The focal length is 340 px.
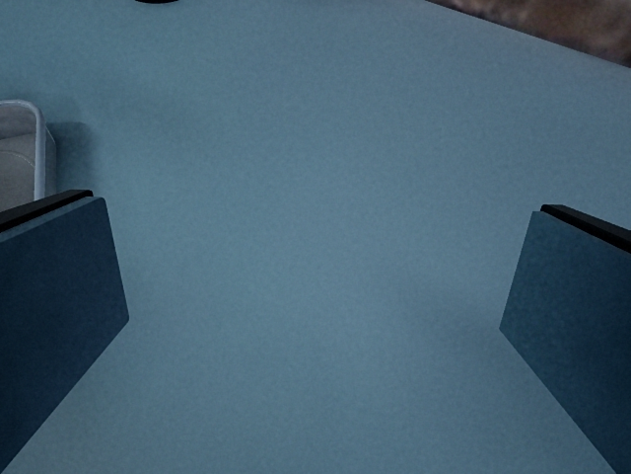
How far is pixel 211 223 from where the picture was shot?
0.26 metres

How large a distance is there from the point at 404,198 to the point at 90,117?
0.929 feet

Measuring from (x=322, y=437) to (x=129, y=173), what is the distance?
242 millimetres

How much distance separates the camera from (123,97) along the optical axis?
0.31 m

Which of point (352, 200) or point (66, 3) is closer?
point (352, 200)

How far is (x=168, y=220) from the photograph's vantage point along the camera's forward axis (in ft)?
0.84

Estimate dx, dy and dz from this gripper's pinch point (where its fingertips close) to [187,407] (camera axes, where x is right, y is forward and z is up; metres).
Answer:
(-0.077, 0.131, -0.095)

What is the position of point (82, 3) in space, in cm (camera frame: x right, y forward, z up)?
(-25.5, 36.9, 25.5)

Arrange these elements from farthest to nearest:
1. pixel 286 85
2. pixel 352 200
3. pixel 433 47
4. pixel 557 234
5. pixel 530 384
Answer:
pixel 433 47, pixel 286 85, pixel 352 200, pixel 530 384, pixel 557 234

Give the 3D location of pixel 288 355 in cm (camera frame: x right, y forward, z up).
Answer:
(-1.7, 21.7, -7.6)

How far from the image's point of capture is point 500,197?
0.913 ft

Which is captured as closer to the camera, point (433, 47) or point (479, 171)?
point (479, 171)

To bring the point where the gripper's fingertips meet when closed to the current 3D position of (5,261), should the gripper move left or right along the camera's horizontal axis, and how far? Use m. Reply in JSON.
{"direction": "left", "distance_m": 0.041}

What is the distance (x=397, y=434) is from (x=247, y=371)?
98mm

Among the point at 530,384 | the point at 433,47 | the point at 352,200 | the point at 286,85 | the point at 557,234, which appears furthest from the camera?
the point at 433,47

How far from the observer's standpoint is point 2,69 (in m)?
0.32

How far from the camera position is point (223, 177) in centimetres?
27.6

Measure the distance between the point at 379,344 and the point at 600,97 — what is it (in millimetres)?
341

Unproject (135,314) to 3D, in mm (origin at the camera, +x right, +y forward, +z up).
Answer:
(-120, 225, -52)

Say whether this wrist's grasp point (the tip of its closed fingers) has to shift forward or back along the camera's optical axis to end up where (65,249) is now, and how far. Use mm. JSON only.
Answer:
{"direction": "back", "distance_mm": 16}

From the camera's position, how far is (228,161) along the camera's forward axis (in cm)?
28.3

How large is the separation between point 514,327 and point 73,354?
0.08m

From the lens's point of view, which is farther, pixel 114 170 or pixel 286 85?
pixel 286 85

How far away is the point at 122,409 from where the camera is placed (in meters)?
0.20

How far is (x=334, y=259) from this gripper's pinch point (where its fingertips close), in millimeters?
178

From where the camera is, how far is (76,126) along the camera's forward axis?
0.29 m

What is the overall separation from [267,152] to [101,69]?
0.628 ft
